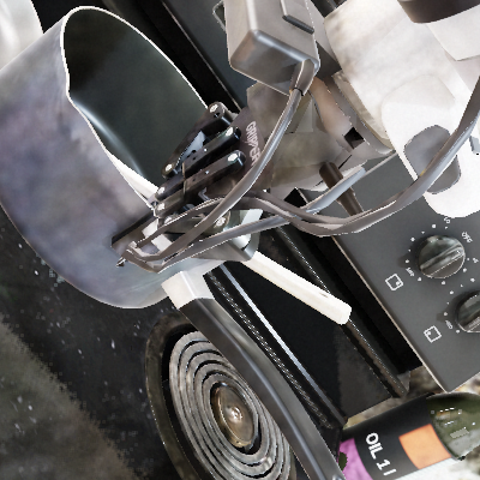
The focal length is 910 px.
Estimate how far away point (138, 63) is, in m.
0.720
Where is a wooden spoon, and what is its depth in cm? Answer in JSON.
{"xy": [340, 312], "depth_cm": 57.4}
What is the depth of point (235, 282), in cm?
105.7
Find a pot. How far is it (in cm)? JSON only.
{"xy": [23, 107], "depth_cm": 58.0}
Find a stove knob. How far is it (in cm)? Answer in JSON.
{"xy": [450, 250], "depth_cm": 94.1}
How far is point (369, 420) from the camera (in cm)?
110.5
